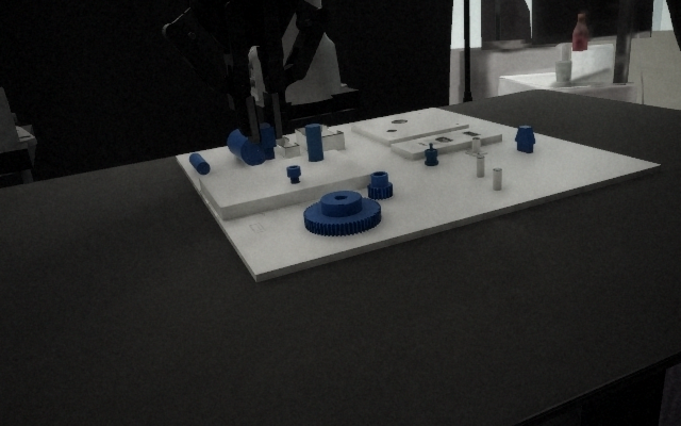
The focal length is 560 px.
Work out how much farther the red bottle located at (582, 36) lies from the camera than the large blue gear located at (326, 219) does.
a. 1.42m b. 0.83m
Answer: a. 1.42m
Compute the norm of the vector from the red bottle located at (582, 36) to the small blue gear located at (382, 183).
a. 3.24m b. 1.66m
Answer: b. 1.66m
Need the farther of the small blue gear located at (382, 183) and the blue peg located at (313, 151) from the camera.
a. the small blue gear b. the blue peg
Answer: b. the blue peg
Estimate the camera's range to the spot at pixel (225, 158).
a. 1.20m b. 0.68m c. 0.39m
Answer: b. 0.68m
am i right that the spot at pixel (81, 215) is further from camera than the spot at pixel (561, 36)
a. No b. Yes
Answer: a. No
